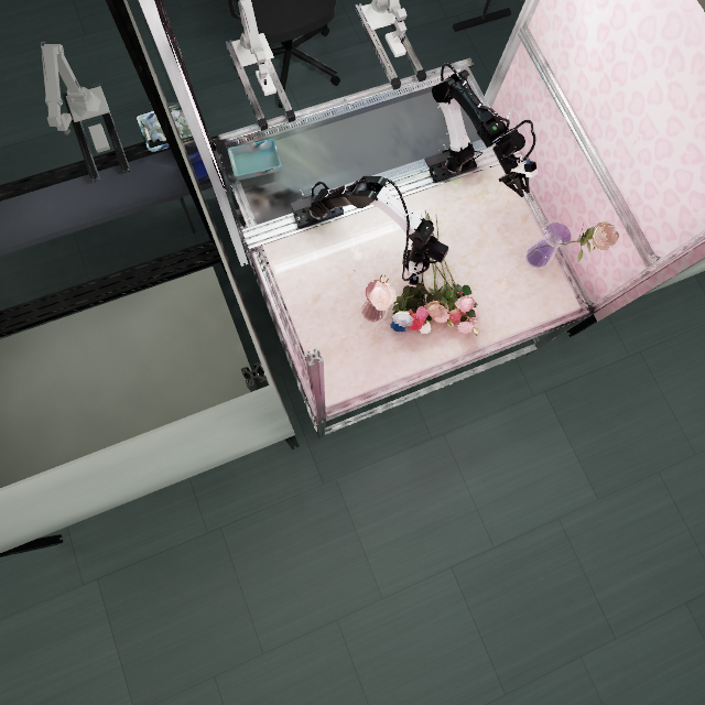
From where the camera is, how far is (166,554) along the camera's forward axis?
2.537 metres

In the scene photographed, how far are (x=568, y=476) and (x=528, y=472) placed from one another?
0.213m

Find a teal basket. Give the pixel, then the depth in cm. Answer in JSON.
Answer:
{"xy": [241, 159], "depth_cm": 222.1}

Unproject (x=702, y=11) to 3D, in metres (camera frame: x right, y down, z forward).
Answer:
(0.894, -0.872, 1.365)

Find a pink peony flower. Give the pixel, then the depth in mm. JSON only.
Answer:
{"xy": [468, 306], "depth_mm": 1996}

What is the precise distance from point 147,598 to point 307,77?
2.998 m

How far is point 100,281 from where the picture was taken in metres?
2.071

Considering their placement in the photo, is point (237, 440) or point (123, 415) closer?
point (237, 440)

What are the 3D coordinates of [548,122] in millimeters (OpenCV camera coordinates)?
(763, -896, 2084)

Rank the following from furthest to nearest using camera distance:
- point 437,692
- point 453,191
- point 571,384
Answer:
point 571,384
point 437,692
point 453,191

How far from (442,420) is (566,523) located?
799 millimetres

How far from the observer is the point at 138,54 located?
1.452m

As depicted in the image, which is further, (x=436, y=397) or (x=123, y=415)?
(x=436, y=397)

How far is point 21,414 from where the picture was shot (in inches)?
75.63

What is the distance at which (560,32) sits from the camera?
184.6 centimetres

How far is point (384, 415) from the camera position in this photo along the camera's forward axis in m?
2.763

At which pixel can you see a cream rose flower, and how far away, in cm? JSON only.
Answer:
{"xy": [609, 234], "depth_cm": 172.1}

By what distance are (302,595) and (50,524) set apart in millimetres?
1261

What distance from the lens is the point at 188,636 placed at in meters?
2.457

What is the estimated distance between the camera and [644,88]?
5.272ft
